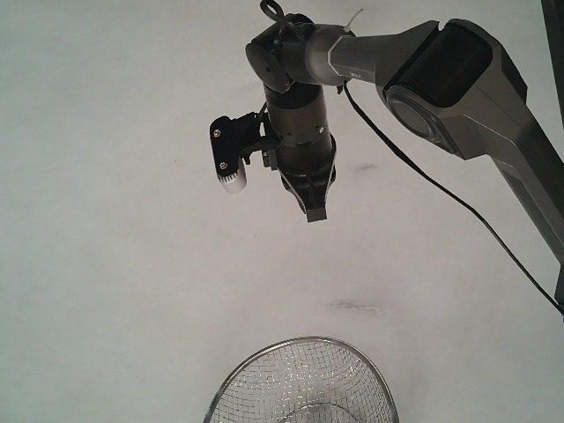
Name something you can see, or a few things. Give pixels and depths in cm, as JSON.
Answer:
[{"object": "silver wire mesh basket", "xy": [270, 349], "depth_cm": 224.0}]

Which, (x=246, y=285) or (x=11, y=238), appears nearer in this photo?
(x=246, y=285)

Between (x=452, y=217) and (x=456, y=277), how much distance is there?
0.257 feet

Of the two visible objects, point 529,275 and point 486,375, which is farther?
point 486,375

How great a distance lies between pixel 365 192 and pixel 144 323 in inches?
11.08

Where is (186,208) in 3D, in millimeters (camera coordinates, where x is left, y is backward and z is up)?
(108, -2481, 3)

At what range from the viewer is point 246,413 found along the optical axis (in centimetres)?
228.9

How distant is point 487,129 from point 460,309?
44.3 cm

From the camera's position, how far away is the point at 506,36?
246.2 cm

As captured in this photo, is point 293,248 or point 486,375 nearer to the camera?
point 486,375

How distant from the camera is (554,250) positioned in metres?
1.980

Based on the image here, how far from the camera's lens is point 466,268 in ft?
7.538

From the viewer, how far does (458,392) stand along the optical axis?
7.260ft

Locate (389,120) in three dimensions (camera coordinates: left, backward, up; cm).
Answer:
(-12.0, -245.1, 10.2)

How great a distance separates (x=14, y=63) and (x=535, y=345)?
2.745ft

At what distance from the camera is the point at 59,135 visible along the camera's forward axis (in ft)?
8.586

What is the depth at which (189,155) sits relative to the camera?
2.526m

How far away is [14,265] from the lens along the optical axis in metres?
2.522
